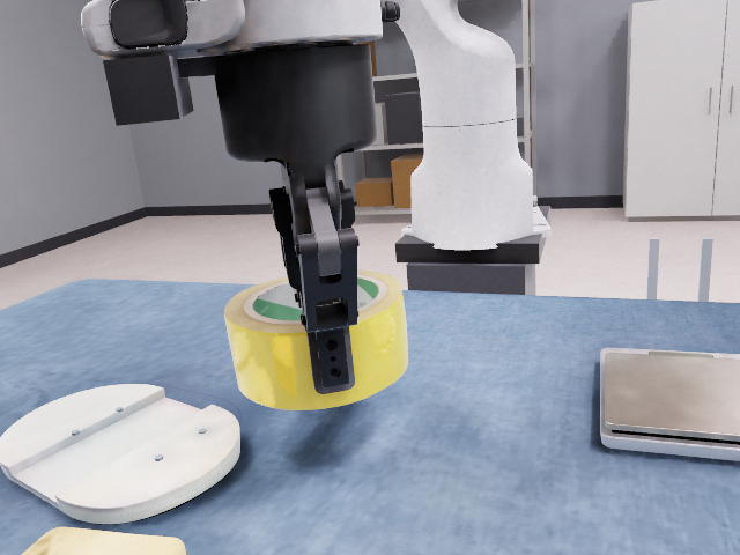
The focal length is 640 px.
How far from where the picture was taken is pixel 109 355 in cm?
57.4

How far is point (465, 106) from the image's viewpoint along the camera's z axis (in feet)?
2.309

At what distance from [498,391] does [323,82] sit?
262mm

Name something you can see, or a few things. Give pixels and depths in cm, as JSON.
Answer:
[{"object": "digital scale", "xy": [701, 414], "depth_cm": 36.1}]

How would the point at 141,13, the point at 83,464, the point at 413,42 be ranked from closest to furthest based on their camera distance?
the point at 141,13 → the point at 83,464 → the point at 413,42

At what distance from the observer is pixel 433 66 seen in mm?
707

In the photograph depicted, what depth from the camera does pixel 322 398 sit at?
349mm

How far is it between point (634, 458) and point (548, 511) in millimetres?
71

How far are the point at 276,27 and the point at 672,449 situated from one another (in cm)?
30.0

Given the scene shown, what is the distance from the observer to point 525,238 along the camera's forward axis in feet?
2.439

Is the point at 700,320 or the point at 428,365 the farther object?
the point at 700,320

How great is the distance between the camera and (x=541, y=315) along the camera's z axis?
1.883 ft

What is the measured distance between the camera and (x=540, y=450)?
0.374 m

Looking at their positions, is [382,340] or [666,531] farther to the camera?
[382,340]

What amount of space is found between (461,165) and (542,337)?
0.874 feet

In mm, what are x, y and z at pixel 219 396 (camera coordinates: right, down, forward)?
(-113, 89, 478)

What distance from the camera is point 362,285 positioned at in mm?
416

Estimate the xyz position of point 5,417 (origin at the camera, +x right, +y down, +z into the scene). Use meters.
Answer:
(-0.272, 0.105, 0.475)
